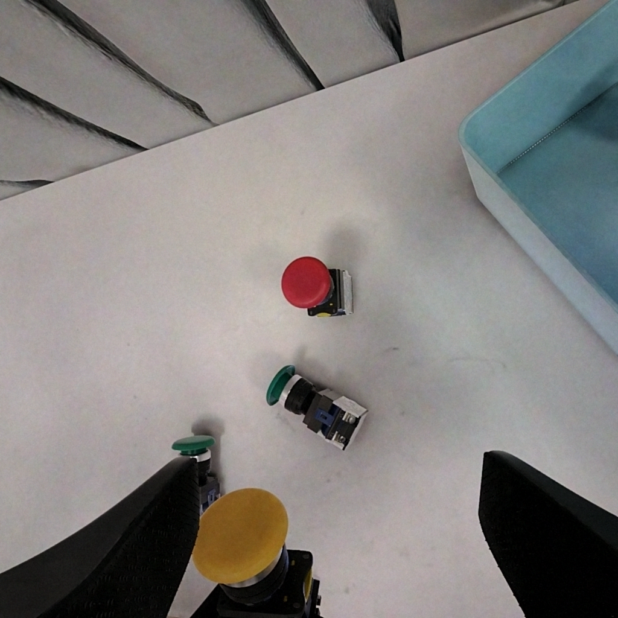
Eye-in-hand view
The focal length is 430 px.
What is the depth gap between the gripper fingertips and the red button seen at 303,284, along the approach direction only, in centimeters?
19.9 cm
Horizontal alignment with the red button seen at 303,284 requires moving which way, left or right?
left
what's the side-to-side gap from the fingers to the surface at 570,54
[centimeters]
right by 14.0 cm
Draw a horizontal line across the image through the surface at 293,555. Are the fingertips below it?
no
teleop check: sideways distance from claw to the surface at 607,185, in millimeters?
right by 201 mm
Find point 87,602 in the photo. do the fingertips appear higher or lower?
higher
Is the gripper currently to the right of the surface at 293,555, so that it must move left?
yes
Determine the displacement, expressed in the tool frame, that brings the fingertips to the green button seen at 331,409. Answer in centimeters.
right by 0.6 cm; down by 8.1 cm; forward by 20.5 cm
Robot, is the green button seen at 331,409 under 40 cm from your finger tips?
yes
